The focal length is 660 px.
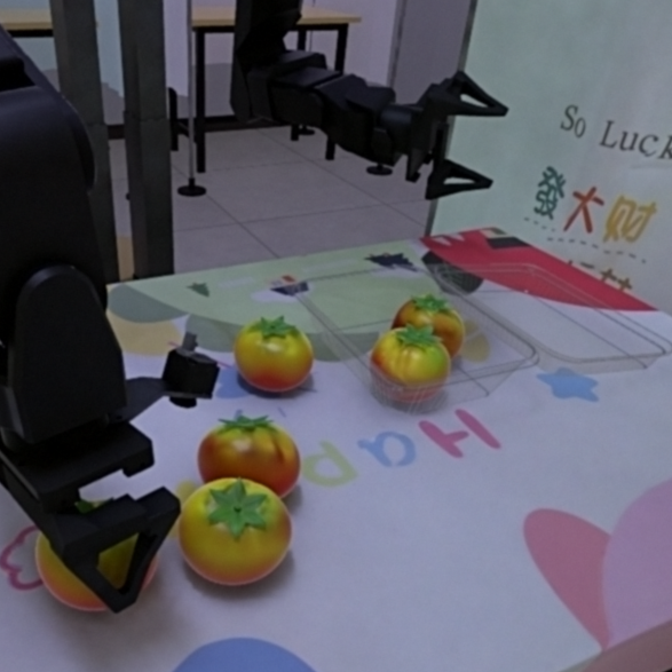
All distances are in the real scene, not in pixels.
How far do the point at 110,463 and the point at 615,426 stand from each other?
0.484m

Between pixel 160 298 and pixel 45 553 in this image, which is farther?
pixel 160 298

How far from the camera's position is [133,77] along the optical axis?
0.936 m

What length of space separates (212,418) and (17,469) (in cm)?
27.5

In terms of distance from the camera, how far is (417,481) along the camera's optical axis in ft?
1.754

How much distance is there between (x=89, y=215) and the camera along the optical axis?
0.950 ft

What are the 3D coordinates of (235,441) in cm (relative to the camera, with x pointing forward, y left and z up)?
(45.4, 7.2, -7.5)

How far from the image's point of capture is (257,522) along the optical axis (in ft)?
1.301

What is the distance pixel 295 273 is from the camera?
859 mm

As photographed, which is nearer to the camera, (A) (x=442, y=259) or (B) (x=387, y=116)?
(B) (x=387, y=116)

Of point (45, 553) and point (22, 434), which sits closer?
point (22, 434)

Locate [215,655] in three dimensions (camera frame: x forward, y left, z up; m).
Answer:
(0.372, 0.072, -0.192)

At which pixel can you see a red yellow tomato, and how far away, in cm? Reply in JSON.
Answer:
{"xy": [239, 514], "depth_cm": 40.0}

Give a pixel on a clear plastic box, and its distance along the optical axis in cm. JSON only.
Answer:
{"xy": [507, 323], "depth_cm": 68.4}

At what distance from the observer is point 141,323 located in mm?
708

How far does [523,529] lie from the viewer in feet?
1.648

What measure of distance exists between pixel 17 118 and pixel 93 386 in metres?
0.121

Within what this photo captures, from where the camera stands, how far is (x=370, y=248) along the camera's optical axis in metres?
0.951

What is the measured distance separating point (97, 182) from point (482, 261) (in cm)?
55.3
